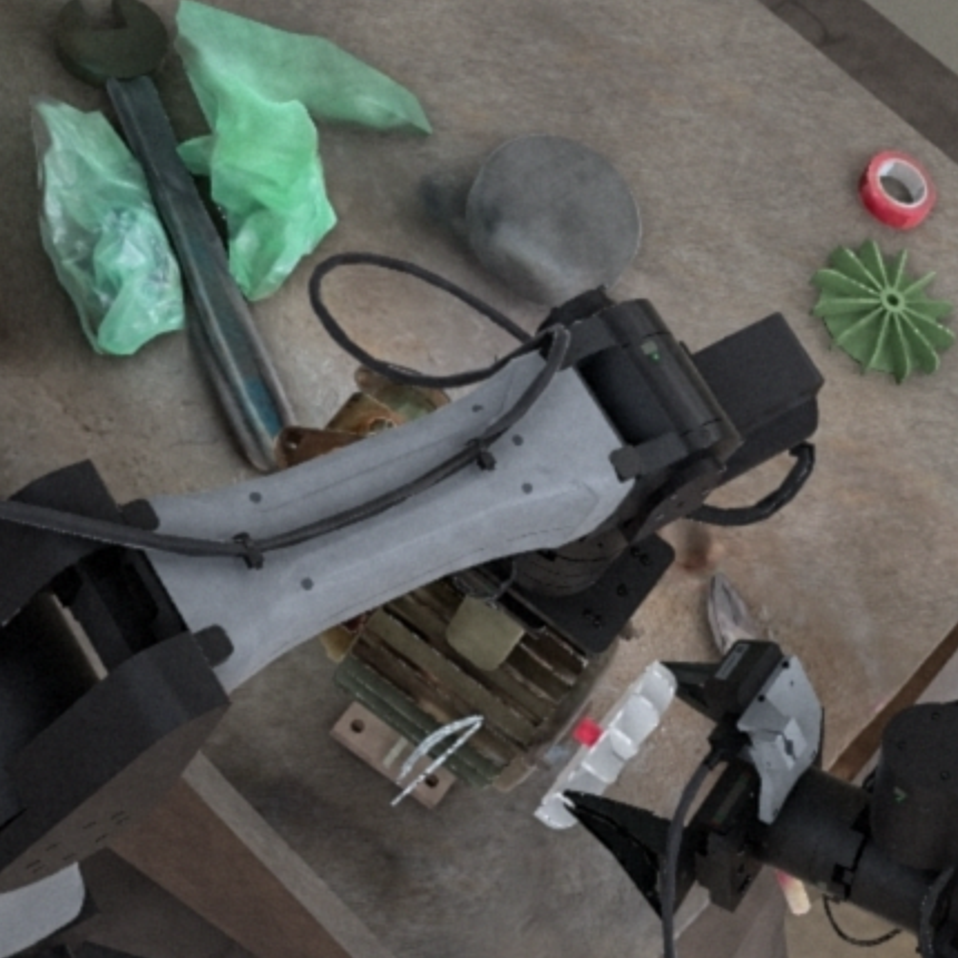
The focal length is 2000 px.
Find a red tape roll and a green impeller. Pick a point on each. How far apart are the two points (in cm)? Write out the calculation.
Red tape roll: pixel (876, 208), depth ≈ 144.8 cm
Green impeller: pixel (856, 288), depth ≈ 139.5 cm
Difference in the image plane ≈ 6.5 cm
Depth difference = 144.8 - 139.5 = 5.3 cm
Distance = sqrt(difference in the image plane^2 + depth difference^2) = sqrt(6.5^2 + 5.3^2) = 8.4 cm
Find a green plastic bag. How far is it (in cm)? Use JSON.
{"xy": [277, 94], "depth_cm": 126.3}
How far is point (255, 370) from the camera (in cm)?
118.4
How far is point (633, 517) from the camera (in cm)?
77.6
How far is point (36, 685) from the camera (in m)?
0.643
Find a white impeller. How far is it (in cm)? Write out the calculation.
Pixel: (627, 711)
Edges: (550, 826), (668, 669)
Size in the image = sqrt((668 - 550)^2 + (826 - 669)^2) = 196 px
True size ≈ 10.6 cm
Depth = focal length * true size / size in the image = 2000 * 10.6 / 196 = 108.2 cm
